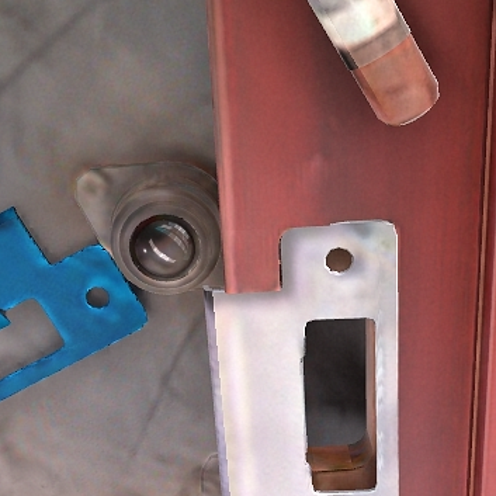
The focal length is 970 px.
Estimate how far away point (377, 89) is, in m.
0.17
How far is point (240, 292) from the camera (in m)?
0.20
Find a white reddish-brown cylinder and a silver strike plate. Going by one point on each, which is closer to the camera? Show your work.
White reddish-brown cylinder: at (388, 89), depth ≈ 17.0 cm
Silver strike plate: at (260, 392), depth ≈ 20.7 cm
Compare the depths: 17.0 < 20.7
Closer to the camera: white reddish-brown cylinder
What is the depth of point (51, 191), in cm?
22.4
